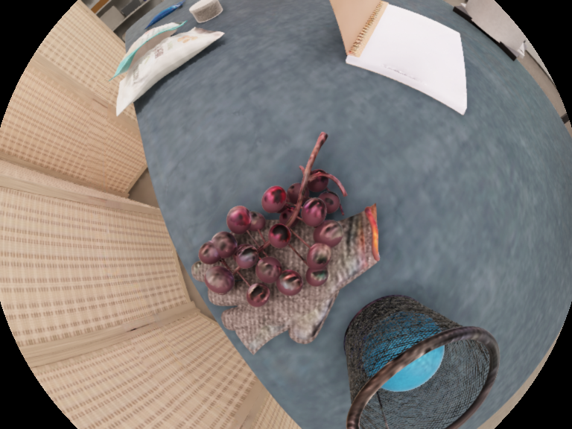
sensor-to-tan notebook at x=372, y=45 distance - 17.5 cm.
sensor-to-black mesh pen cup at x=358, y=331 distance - 12.3 cm.
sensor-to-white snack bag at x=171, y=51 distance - 20.7 cm.
